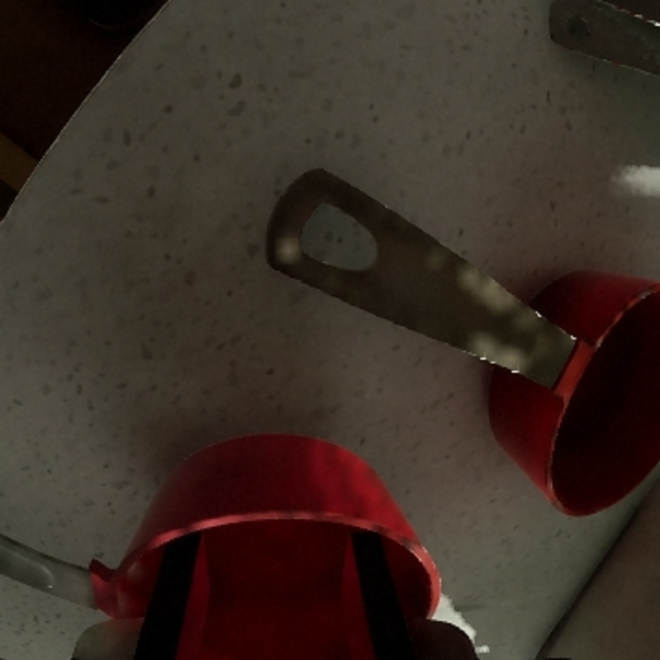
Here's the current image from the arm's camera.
[request] Which direction and how far sideways to align the fingertips with the red measuring cup at x=592, y=371, in cm?
[reply] Should be 11.3 cm to the right.
[request] What is the projected distance from the fingertips to the red measuring cup at x=592, y=371 along the approach direction, in cm?
[reply] Around 4.9 cm forward.
[request] Which vertical adjustment, up or down in the camera picture, aims the jaws straight at the red measuring cup at x=592, y=371?
[reply] Up, toward the red measuring cup at x=592, y=371.
